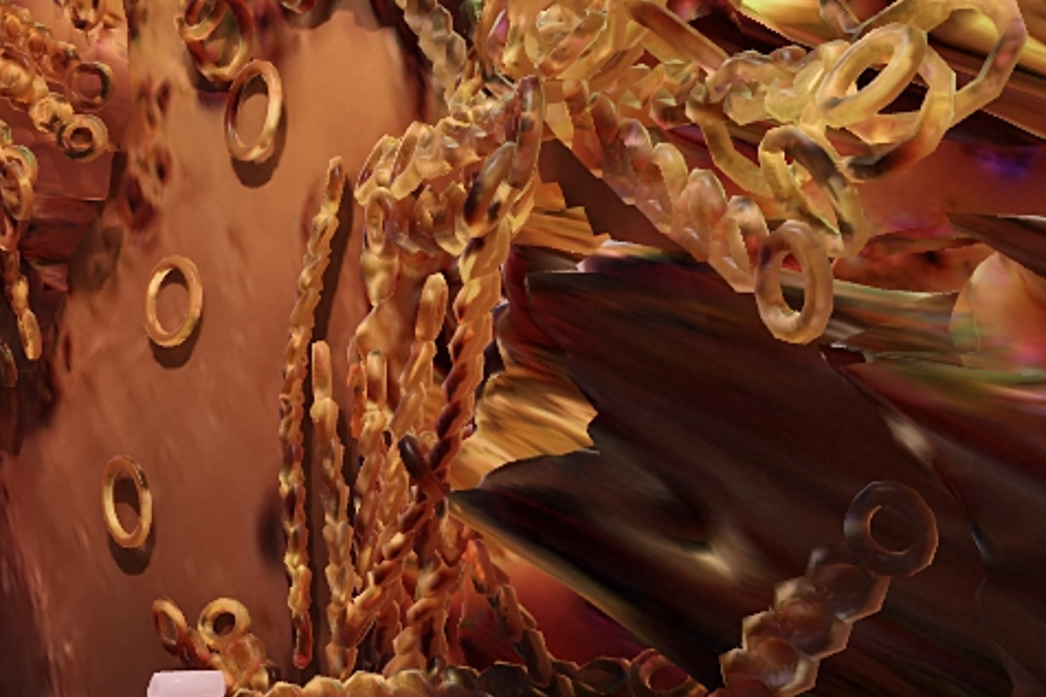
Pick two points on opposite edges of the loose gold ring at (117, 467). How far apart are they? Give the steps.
Physical size ≈ 2.9 cm
Opposite edges: (126, 455), (126, 546)
Apparent size = 546 − 455 = 91 px
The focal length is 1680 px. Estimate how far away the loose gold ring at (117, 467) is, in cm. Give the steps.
Distance = focal length × physical size / apparent size = 1680 × 2.9 / 91 = 53.5 cm
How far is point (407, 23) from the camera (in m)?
0.431
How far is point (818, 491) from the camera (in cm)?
30.1
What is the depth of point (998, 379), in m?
0.268
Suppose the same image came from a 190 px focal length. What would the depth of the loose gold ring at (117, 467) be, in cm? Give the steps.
Distance = focal length × physical size / apparent size = 190 × 2.9 / 91 = 6.1 cm
